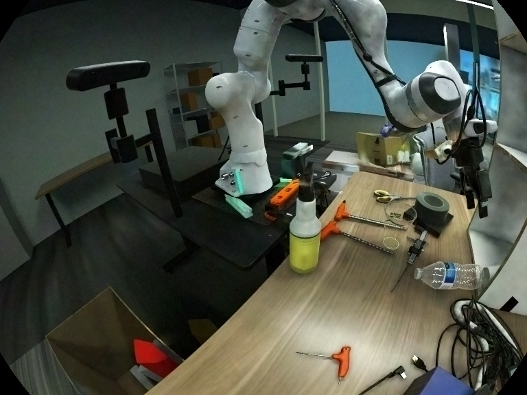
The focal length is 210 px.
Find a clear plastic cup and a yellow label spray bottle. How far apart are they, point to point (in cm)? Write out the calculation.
Clear plastic cup: at (396, 216), depth ≈ 50.9 cm
Yellow label spray bottle: at (304, 222), depth ≈ 41.5 cm
Offset across the image ≈ 29.1 cm
Depth offset = 50.9 - 41.5 = 9.4 cm
Distance = √(offset across the image² + depth offset²) = √(29.1² + 9.4²) = 30.6 cm
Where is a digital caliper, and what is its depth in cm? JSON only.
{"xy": [412, 252], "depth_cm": 45.7}
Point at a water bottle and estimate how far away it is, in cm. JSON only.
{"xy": [446, 271], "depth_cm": 32.0}
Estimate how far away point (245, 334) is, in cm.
34.9
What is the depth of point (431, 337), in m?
0.255
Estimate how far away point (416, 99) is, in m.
0.292
